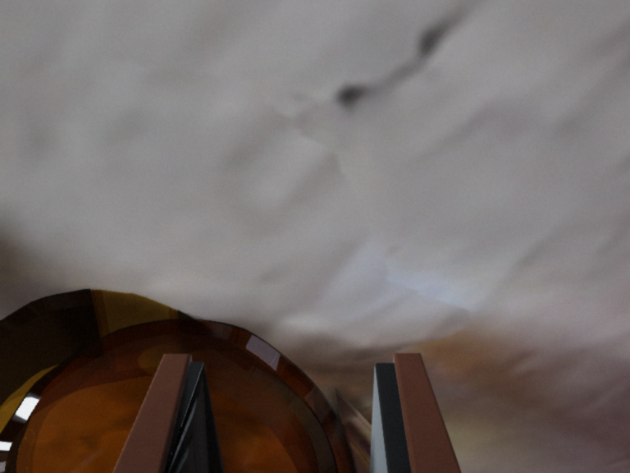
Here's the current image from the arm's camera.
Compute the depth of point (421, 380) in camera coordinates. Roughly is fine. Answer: 11 centimetres
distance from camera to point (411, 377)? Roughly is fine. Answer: 11 centimetres
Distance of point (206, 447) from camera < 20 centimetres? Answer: yes
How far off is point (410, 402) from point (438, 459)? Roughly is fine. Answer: 1 centimetre
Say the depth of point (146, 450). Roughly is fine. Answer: 9 centimetres
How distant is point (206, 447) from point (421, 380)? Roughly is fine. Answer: 4 centimetres
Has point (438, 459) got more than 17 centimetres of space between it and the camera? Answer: no
